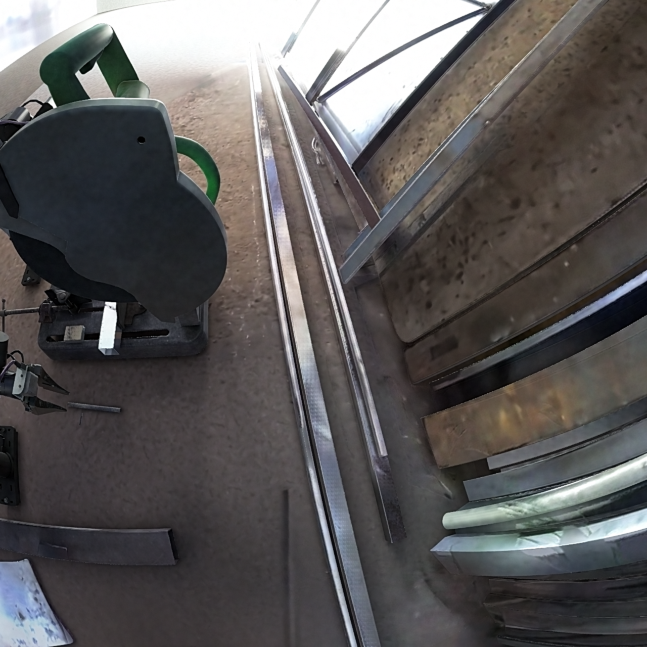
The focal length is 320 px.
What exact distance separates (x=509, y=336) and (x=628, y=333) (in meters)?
0.247

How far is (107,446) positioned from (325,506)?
19.95 inches

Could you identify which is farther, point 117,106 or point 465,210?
point 465,210

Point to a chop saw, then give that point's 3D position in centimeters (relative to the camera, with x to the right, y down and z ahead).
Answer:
(83,175), at (-24.7, -15.2, 23.4)

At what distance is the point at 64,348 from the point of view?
22.13 inches

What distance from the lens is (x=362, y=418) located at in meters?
0.683

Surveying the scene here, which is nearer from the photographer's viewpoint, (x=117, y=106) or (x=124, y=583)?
(x=117, y=106)

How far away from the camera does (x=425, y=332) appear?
74.9cm

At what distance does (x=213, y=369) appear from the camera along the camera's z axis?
0.700 meters

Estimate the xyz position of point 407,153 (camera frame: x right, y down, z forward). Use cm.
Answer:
(25.0, -50.4, 82.6)

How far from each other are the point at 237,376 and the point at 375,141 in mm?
839

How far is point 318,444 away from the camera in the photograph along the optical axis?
636 millimetres

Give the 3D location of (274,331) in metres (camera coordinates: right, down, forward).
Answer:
(-0.122, 0.021, 0.776)

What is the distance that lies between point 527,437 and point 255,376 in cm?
61.0

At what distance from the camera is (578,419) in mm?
429

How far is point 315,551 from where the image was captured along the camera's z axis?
1.828 feet

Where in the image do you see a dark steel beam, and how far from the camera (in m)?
[142,546], 0.451 m

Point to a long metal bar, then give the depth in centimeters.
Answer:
(368, 637), 44.1 centimeters

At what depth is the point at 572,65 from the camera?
1.191ft

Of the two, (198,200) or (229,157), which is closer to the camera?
(198,200)
